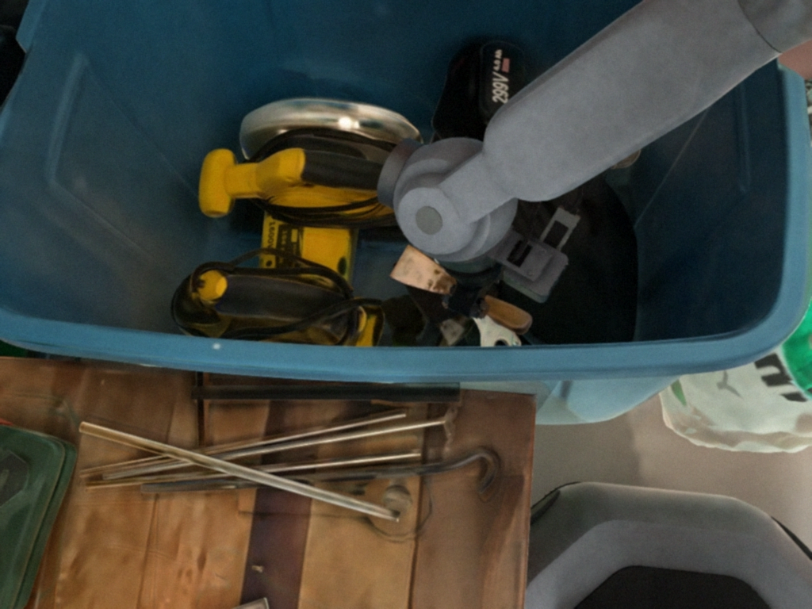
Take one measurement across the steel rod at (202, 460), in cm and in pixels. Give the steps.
Real span ≈ 29.0 cm
Edge pixels: (80, 426), (399, 516)
Span in pixels = √((399 − 80)² + (516 − 426)²) = 331 px
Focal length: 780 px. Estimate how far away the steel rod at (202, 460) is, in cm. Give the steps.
Depth = focal length × real span ÷ span in pixels = 780 × 29.0 ÷ 331 = 68.3 cm
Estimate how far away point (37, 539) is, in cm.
65.3
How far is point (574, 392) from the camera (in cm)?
71.2
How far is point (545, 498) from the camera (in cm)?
128.5
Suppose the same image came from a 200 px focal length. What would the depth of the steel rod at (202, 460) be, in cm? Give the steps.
Depth = focal length × real span ÷ span in pixels = 200 × 29.0 ÷ 331 = 17.5 cm
